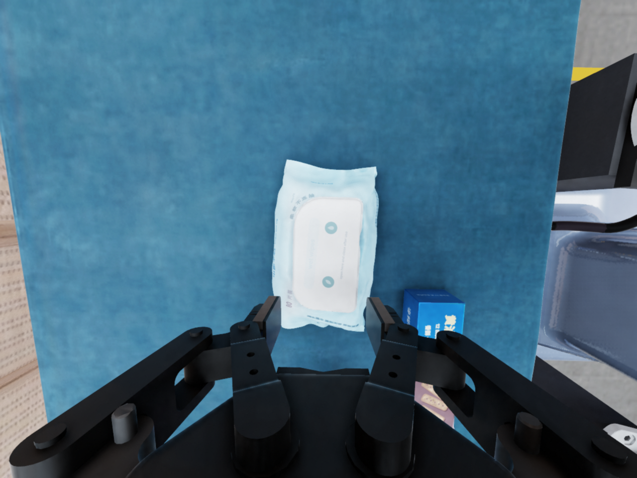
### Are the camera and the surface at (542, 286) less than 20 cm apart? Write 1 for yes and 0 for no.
0

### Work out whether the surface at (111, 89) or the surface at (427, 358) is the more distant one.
Looks like the surface at (111, 89).

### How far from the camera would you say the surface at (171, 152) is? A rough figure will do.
Around 31 cm.

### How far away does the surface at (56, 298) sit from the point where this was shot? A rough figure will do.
Roughly 34 cm from the viewpoint.

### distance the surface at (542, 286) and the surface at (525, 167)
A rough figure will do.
I'd say 16 cm.

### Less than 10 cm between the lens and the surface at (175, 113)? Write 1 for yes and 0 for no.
0

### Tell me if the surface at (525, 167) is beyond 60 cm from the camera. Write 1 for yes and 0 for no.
0

